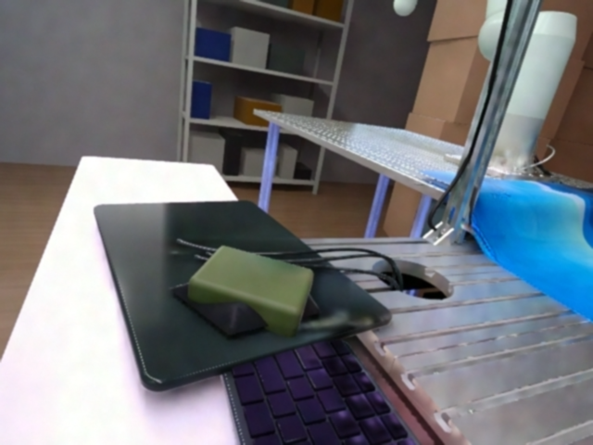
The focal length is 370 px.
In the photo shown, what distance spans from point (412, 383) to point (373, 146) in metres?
0.900

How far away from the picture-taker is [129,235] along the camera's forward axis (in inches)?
16.73

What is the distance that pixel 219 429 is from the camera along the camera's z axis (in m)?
0.242

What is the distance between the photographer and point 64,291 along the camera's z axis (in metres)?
0.348

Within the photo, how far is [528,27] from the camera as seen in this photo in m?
0.503

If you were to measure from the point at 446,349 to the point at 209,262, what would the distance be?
23.3 cm

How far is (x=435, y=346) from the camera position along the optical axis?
0.342 meters

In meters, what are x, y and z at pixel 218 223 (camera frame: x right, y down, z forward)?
(-0.107, 0.002, 0.499)

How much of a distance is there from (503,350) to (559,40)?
84.5 cm

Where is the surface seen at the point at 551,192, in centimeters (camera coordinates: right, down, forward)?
(54.9, -6.5, 78.7)

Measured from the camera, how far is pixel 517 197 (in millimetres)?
691

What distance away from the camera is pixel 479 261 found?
558mm

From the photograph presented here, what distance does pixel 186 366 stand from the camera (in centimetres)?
25.5

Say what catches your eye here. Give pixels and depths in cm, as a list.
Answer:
- olive-green block (265,287): 31.3 cm

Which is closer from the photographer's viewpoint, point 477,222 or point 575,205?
point 477,222

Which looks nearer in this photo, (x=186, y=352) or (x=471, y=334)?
(x=186, y=352)

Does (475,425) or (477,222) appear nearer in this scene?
(475,425)

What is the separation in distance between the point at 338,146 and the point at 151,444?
86.5 centimetres
